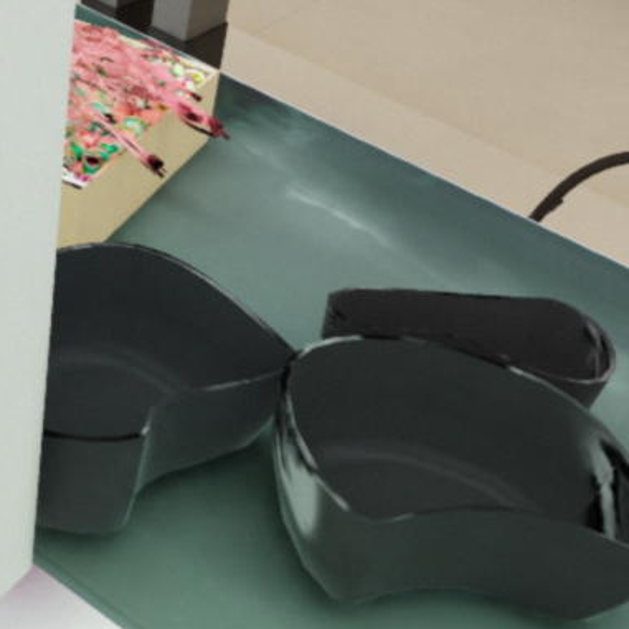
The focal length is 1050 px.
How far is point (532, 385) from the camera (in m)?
0.458
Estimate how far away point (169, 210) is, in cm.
61.9
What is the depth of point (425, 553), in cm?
40.5
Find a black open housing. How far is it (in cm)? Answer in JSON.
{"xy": [466, 510], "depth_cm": 39.1}
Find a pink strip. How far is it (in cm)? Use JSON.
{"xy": [193, 116], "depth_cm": 58.1}
